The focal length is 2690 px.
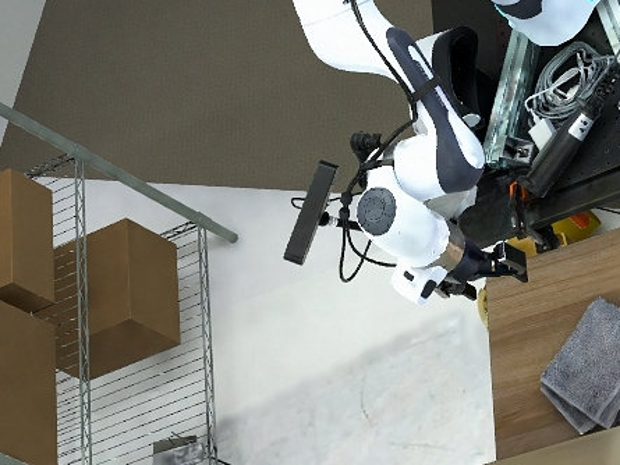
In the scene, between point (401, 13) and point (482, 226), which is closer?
point (482, 226)

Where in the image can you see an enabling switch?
(583, 116)

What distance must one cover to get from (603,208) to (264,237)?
0.867m

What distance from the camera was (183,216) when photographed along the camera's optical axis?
5.757 m

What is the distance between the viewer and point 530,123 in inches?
177.85

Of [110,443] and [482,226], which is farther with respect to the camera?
[110,443]

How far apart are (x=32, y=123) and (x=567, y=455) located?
1.698 m

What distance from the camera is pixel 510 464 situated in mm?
4164

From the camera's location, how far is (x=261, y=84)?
19.677 feet

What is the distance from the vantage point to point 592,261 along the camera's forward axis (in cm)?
436.8

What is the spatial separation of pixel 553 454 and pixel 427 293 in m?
0.346

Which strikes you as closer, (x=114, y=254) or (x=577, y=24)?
(x=577, y=24)

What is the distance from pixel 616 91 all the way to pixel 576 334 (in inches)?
16.87

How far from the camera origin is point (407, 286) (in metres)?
4.000

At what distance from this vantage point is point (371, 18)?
390.9cm

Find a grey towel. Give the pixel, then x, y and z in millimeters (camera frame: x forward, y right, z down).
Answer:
(602, 368), at (4258, 464, 215)

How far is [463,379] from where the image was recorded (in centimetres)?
536.0

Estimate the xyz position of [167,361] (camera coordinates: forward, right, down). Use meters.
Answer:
(5.876, -0.310, 0.281)

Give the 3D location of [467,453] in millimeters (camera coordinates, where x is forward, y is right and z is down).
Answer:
(5289, 310, 435)
